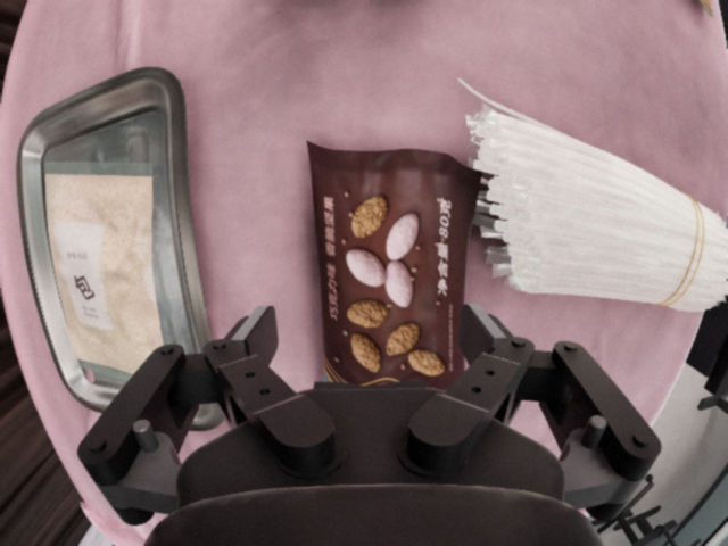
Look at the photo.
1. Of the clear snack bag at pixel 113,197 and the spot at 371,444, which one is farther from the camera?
the clear snack bag at pixel 113,197
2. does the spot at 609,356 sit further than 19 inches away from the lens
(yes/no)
no
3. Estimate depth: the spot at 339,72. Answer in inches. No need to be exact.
around 7 inches
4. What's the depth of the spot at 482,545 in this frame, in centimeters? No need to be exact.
around 2 centimeters
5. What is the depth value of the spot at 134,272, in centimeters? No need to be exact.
around 18 centimeters
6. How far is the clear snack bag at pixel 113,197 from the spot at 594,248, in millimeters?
around 280 millimeters
